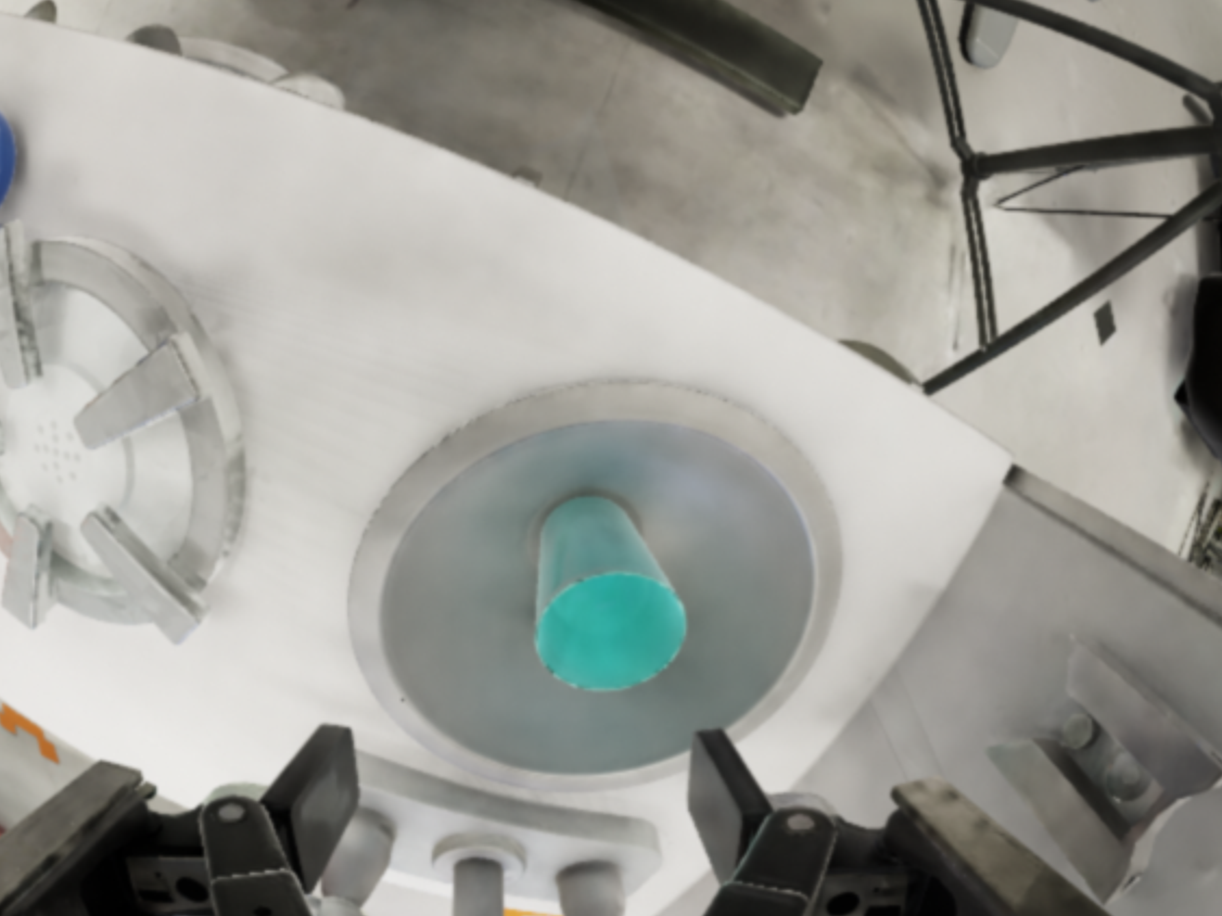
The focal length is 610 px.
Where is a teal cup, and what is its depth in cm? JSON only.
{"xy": [587, 595], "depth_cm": 23.1}
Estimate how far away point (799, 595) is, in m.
0.19
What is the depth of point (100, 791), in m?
0.06
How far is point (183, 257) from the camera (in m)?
0.15
